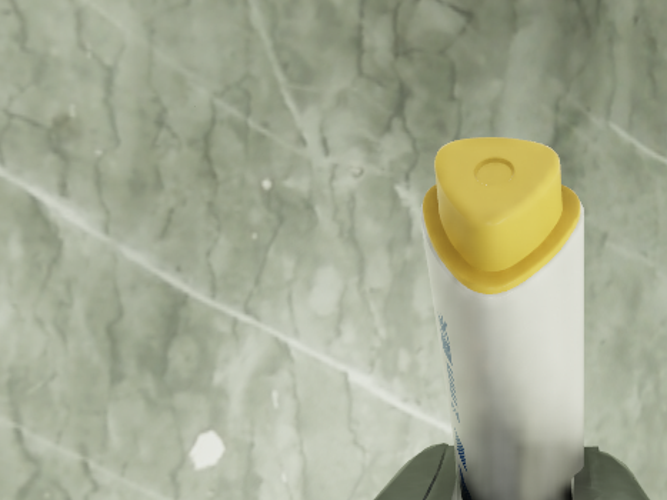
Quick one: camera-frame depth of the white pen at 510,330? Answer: 107 mm
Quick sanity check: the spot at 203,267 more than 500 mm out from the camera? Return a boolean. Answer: false
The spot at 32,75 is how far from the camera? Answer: 254 mm
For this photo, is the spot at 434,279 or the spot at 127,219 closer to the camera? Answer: the spot at 434,279
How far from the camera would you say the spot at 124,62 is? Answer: 258 mm
